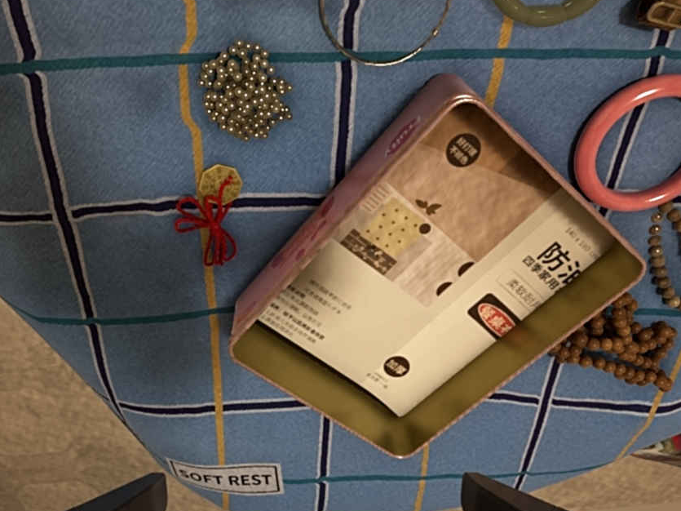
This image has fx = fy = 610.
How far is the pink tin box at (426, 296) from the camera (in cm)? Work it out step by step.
Actual span: about 16.4 cm
Edges: (325, 198), (512, 378)
Span in pixels = sqrt((512 - 325)^2 + (378 - 198)^2) = 260 px
Distance = focal length * actual span / span in pixels = 610 * 16.4 / 260 = 38.5 cm
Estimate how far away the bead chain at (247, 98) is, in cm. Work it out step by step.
Actual span: about 4.6 cm
Edges: (218, 57), (270, 129)
Span in pixels = sqrt((270 - 218)^2 + (129 - 57)^2) = 89 px
Distance = focal length * actual span / span in pixels = 610 * 4.6 / 89 = 31.5 cm
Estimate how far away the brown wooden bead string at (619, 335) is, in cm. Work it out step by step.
Actual span: about 5.3 cm
Edges: (608, 373), (632, 295)
Span in pixels = sqrt((632 - 608)^2 + (373 - 295)^2) = 82 px
Distance = focal length * actual span / span in pixels = 610 * 5.3 / 82 = 39.4 cm
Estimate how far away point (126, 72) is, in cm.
30.7
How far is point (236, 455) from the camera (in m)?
0.48
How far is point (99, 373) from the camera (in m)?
0.43
